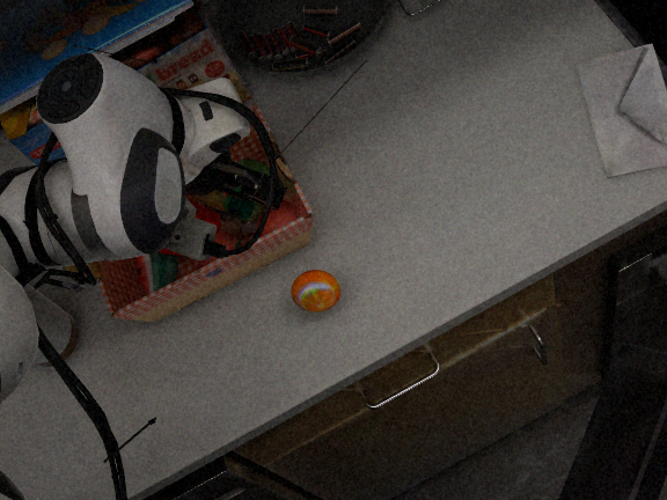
Query: How far away from the viewer does the white paper at pixel (622, 80) sit?
Result: 108.0 cm
Query: How far away from the viewer does the point at (567, 217) sit?
Result: 103.5 cm
Query: How far away from the viewer does the point at (327, 45) sit?
Result: 121.1 cm
